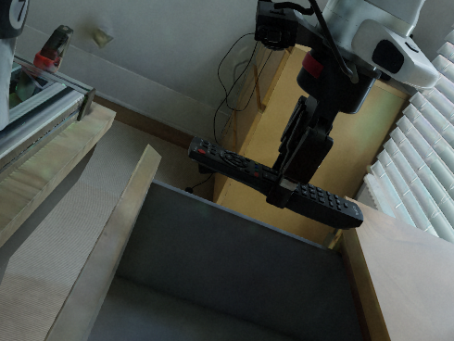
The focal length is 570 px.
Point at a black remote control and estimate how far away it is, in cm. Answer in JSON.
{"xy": [260, 182], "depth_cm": 61.0}
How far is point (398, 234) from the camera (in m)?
0.785
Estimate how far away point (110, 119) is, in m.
0.799
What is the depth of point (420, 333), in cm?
57.1
